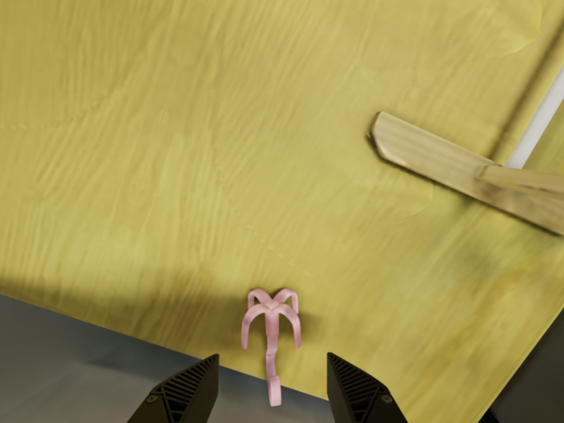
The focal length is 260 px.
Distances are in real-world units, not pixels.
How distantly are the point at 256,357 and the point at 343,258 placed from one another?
148mm

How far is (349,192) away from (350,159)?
2.9cm

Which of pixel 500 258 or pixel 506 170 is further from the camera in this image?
pixel 500 258

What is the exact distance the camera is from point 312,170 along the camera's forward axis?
0.776 feet

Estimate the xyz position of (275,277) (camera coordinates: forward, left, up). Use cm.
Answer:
(26.5, 0.6, -6.6)

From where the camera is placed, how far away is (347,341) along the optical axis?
0.285m

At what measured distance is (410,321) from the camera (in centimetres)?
27.8

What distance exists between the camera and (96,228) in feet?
0.828

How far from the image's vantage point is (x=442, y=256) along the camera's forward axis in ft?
0.847

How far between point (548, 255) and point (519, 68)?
0.585 ft

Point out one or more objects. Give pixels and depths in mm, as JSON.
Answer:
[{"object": "wooden clothes rack", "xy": [475, 173], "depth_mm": 222}, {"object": "pink hook", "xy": [273, 383], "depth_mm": 249}]

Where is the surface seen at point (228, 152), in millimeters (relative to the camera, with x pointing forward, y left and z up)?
(233, 47, 52)

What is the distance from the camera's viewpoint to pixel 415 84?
0.713ft

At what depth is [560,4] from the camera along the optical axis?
20.2 centimetres

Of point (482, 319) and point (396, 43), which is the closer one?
point (396, 43)

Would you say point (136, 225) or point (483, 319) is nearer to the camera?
point (136, 225)

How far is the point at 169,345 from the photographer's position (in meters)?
0.288

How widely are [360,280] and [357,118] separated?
0.511 feet
